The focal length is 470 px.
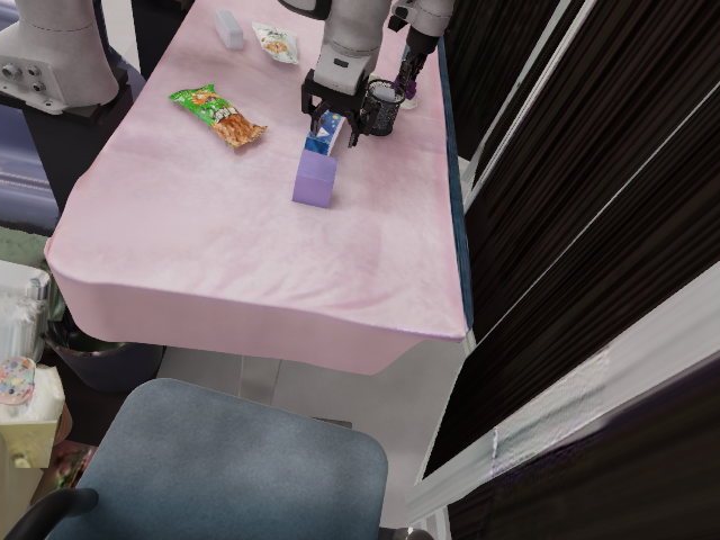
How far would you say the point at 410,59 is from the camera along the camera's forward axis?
3.661ft

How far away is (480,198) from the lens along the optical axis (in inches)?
63.24

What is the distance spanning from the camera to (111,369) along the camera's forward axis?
3.907 feet

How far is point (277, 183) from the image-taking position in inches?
36.73

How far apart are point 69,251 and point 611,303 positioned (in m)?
0.834

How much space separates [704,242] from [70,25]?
100.3 centimetres

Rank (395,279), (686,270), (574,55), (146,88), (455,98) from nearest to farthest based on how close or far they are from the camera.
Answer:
(686,270) < (395,279) < (146,88) < (574,55) < (455,98)

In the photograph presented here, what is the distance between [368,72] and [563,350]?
0.559 m

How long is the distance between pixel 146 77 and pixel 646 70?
51.09 inches

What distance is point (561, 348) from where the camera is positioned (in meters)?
0.796

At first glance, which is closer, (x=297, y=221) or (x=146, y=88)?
(x=297, y=221)

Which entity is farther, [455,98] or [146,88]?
[455,98]

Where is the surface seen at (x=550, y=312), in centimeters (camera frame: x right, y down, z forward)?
(39.4, 8.7, 94.4)

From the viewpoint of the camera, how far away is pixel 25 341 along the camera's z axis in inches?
41.78

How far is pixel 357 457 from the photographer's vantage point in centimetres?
93.1

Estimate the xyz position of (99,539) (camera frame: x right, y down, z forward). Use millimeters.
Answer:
(-411, 427, 769)

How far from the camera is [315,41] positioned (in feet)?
4.233

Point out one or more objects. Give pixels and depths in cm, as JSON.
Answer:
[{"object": "black mesh pen holder", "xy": [377, 132], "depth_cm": 109.6}, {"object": "white snack bag", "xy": [282, 45], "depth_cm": 115.8}, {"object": "purple cube", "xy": [317, 190], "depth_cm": 88.6}]
